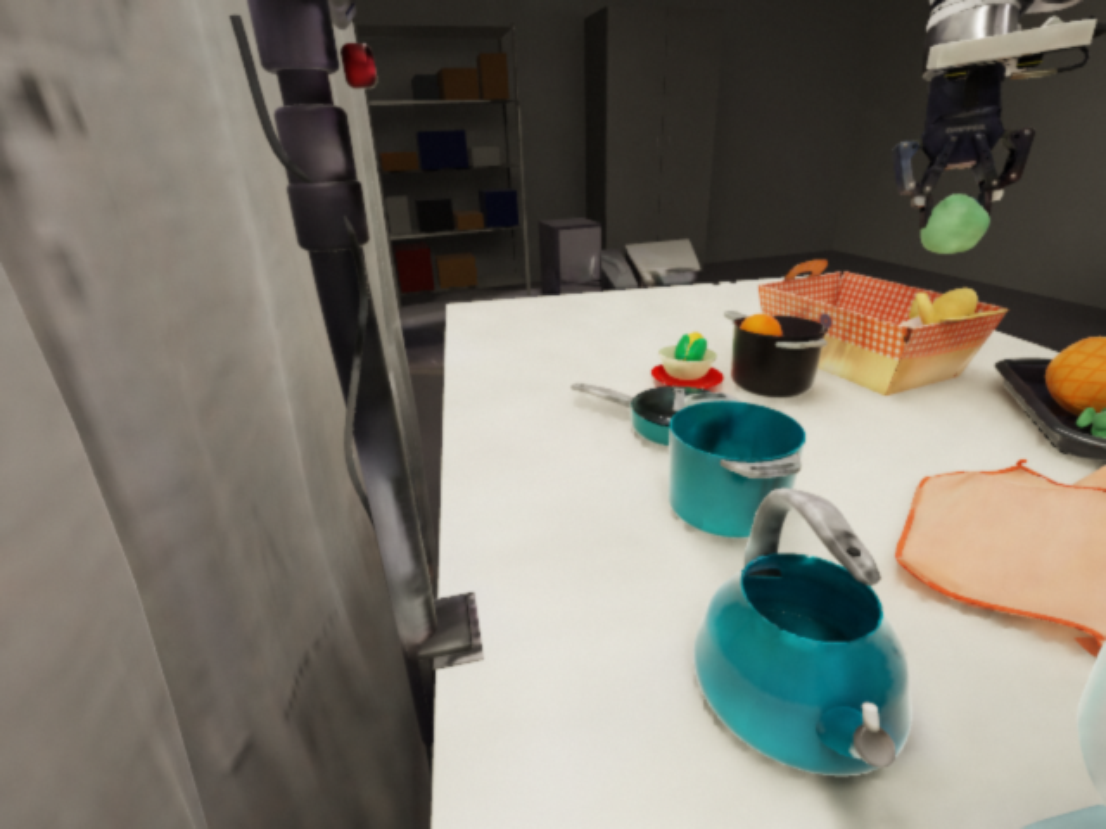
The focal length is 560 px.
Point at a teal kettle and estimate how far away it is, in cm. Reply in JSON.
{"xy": [759, 643], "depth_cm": 30.9}
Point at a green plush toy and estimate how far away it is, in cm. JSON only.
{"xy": [954, 213], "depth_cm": 66.6}
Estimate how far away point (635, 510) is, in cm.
52.9
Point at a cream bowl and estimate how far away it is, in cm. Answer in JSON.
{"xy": [676, 368], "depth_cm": 77.5}
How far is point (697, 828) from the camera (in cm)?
28.5
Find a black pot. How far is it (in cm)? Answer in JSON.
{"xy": [773, 360], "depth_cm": 70.8}
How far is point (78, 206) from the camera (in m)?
0.249
